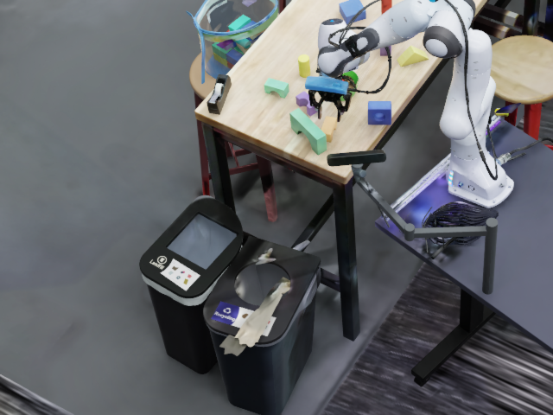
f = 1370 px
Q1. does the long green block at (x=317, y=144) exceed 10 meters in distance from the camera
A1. Nope

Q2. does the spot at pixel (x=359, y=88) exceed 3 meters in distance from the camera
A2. Yep

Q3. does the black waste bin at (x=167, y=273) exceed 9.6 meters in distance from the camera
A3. Nope

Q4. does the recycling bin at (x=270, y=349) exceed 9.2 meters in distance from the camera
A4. Nope

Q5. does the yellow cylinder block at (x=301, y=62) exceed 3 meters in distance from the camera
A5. Yep

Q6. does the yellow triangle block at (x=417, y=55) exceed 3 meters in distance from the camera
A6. Yep

